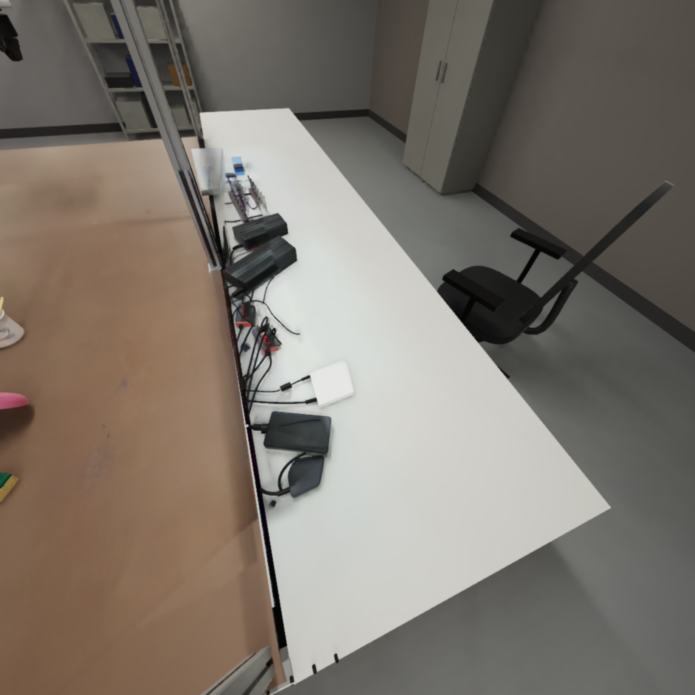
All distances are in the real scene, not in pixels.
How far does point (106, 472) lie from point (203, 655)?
42.9 centimetres

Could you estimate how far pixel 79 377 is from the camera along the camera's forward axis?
844 millimetres

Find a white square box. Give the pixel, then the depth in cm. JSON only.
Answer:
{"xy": [338, 383], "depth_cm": 85.9}

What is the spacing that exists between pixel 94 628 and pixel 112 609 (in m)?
0.032

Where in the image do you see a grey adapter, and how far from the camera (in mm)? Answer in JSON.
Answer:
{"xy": [307, 472], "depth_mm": 697}

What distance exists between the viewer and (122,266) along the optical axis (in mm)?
1161

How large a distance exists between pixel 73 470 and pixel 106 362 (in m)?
0.316

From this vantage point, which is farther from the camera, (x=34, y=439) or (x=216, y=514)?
(x=34, y=439)

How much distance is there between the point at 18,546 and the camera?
1.955ft

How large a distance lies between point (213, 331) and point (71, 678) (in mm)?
766

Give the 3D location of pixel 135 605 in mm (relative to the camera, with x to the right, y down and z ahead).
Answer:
(-390, 474, 548)

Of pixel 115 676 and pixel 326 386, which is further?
pixel 326 386

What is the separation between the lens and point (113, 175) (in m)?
1.655

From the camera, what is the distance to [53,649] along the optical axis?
0.509 m

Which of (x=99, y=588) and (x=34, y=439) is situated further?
(x=34, y=439)

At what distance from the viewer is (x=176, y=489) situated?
0.672m

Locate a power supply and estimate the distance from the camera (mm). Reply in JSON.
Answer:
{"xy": [249, 235], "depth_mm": 1266}

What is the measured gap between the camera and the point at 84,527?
620mm

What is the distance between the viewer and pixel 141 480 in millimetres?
681

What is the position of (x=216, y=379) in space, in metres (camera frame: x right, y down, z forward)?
(-0.376, 0.093, 0.857)

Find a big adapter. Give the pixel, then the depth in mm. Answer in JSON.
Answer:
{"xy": [313, 432], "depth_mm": 743}
